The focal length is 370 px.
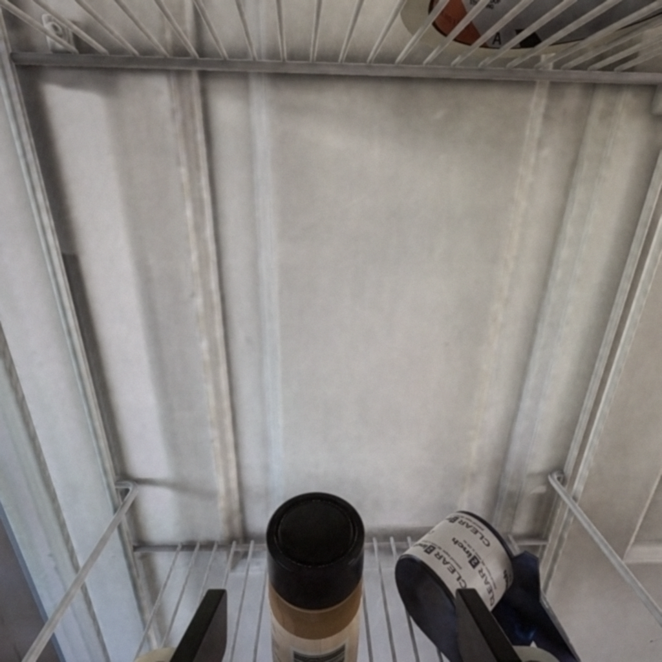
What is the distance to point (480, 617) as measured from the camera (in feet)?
0.388

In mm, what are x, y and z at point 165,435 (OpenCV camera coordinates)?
(-108, 69, 240)

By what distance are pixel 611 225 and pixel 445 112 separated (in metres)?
0.113

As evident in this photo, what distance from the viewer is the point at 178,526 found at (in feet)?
0.882

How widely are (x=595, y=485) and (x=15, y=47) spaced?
428 mm

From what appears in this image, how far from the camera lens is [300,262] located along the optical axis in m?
0.207

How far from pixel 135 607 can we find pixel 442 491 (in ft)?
0.872

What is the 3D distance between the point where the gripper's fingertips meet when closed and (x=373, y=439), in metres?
0.112

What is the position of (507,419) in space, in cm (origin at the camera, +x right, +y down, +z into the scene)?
(12.4, 6.2, 25.8)

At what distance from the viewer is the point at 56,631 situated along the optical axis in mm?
360

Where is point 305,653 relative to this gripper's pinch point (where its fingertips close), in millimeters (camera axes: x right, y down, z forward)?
(-15, 32, 10)

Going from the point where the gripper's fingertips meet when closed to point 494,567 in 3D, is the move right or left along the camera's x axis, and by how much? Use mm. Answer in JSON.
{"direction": "right", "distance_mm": 91}

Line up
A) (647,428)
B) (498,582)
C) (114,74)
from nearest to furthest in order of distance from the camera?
(114,74)
(498,582)
(647,428)

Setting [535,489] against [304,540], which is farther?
[535,489]

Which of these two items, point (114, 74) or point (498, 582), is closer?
point (114, 74)

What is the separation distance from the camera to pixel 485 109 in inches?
7.21

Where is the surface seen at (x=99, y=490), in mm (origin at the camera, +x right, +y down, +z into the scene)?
(-161, 111, 254)

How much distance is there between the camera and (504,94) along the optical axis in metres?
0.181

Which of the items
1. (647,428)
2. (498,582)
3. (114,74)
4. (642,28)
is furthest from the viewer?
(647,428)

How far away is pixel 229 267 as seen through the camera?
21.2 cm

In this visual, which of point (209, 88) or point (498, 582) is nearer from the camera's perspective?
point (209, 88)

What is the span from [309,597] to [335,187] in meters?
0.189

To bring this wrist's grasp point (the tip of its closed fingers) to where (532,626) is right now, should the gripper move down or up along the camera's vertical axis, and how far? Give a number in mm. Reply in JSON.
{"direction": "down", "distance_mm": 65}

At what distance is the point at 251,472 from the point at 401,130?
23.9cm

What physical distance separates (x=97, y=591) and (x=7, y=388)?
6.82 inches

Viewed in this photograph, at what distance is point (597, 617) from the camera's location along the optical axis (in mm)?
328

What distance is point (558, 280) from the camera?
0.219 metres
